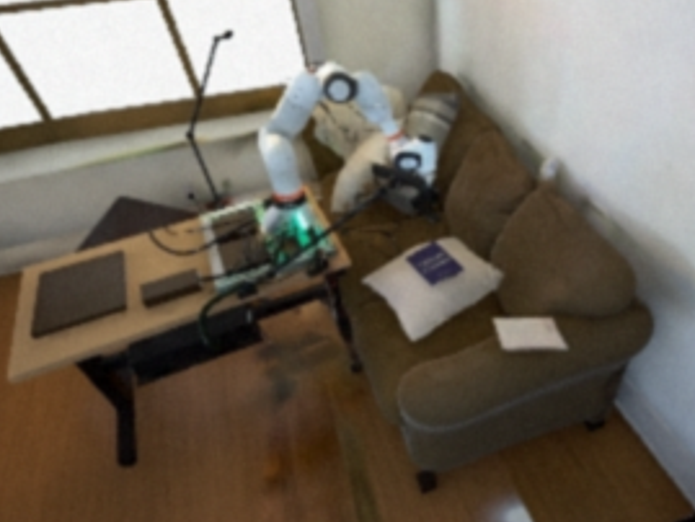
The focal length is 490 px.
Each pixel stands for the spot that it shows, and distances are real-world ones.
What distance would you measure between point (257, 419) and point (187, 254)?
0.819m

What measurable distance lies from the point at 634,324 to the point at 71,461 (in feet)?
7.914

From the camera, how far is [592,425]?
6.287 feet

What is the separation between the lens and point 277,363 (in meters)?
2.592

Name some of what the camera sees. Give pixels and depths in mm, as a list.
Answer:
- white pillow (479,277): 1915 mm
- white rectangular slab (510,339): 1480 mm
- purple book (430,267): 1976 mm

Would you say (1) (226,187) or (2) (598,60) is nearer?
(2) (598,60)

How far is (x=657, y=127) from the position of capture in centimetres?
141.3

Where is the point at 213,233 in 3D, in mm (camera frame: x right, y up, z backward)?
(-520, 105, -2180)

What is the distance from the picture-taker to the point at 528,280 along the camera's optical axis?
66.66 inches

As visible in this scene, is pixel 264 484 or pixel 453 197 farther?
pixel 453 197

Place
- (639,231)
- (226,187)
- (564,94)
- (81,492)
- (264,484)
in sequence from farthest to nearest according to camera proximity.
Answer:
(226,187) → (81,492) → (264,484) → (564,94) → (639,231)

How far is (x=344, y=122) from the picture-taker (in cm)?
283.7

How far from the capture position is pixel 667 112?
53.41 inches

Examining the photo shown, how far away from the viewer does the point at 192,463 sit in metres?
2.258

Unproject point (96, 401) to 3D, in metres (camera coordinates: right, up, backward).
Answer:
(-1.168, -0.690, -2.630)

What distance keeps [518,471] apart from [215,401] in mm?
1443

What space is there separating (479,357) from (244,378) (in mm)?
1435

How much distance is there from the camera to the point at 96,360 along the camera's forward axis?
7.373 feet
